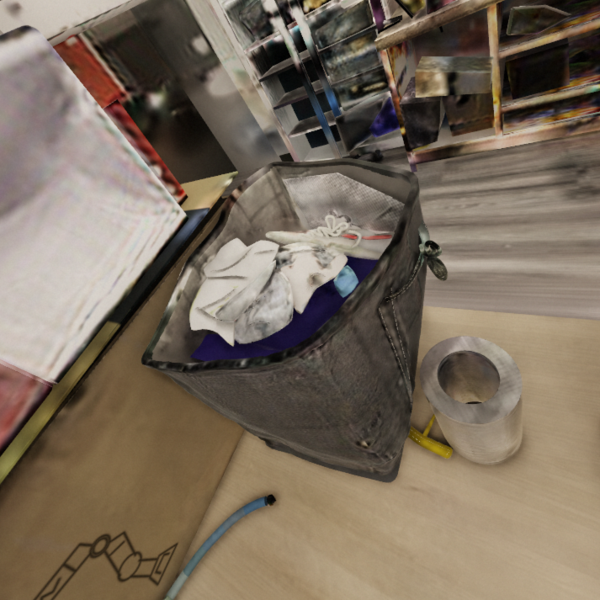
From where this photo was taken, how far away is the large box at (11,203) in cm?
32.8 cm
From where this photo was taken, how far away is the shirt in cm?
40.4 cm
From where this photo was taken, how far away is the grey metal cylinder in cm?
33.4 cm
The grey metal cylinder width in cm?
10.2 cm
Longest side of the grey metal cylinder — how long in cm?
17.2 cm
